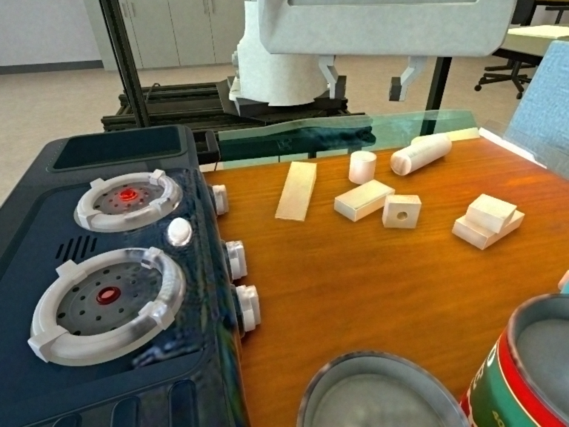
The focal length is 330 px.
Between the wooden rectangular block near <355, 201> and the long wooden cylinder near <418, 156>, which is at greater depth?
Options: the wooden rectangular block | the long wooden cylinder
the long wooden cylinder
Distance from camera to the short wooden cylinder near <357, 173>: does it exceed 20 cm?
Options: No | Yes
Yes
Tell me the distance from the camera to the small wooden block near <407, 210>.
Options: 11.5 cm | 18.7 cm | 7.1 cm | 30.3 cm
30.3 cm
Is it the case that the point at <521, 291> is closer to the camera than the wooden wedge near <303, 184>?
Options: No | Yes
Yes
